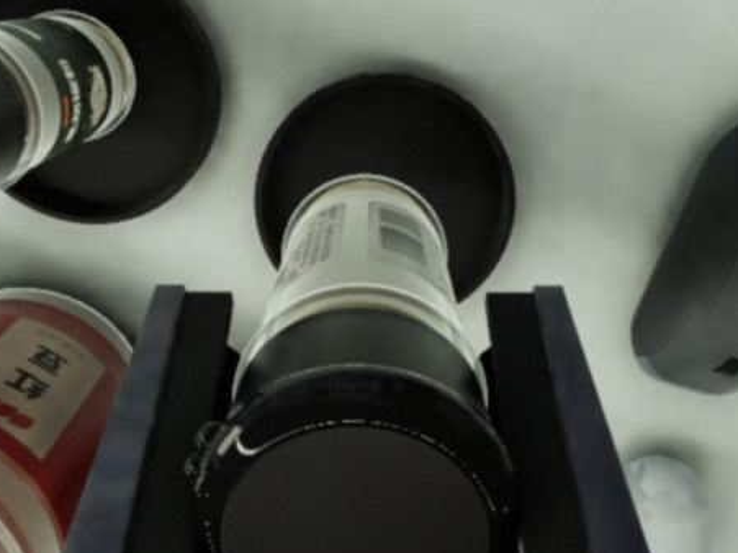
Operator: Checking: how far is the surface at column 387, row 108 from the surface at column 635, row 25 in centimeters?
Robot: 8.3 cm
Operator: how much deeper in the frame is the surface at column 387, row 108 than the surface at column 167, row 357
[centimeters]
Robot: 13.9 cm
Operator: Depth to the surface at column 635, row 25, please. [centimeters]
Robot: 24.2 cm
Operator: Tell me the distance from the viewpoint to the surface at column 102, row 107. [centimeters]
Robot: 22.0 cm
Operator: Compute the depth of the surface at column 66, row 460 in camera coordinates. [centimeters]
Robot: 22.0 cm
